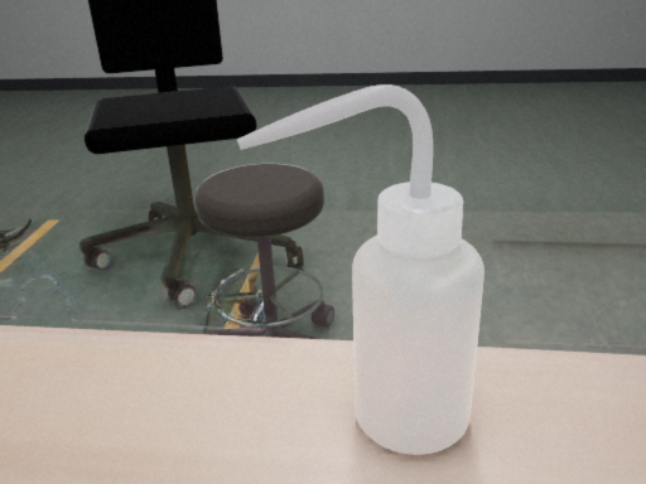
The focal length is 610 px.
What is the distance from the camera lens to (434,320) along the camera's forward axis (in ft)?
0.721

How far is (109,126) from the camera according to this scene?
158.1cm

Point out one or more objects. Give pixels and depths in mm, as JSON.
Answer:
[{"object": "office chair", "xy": [139, 121], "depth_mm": 1612}, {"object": "white wash bottle", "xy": [410, 414], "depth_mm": 241}, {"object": "stool", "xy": [247, 213], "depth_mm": 1195}]

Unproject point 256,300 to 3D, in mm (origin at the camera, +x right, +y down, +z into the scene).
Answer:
(-173, 153, 1587)

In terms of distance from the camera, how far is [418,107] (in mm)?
208

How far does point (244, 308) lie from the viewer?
5.309ft

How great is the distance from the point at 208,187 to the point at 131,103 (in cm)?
64.7

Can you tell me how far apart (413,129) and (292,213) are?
1008mm

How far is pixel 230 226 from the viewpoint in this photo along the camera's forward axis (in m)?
1.213

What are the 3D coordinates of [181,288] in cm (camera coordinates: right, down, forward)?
(-39.6, 12.8, 169.2)

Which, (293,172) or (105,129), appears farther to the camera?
(105,129)

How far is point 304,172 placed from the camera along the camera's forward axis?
1.358 metres

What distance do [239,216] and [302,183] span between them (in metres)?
0.174

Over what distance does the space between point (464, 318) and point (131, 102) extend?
1746 mm

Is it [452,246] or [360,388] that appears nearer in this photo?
[452,246]

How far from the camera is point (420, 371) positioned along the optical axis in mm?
230

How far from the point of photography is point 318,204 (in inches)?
50.17

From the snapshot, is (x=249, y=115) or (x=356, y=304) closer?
(x=356, y=304)
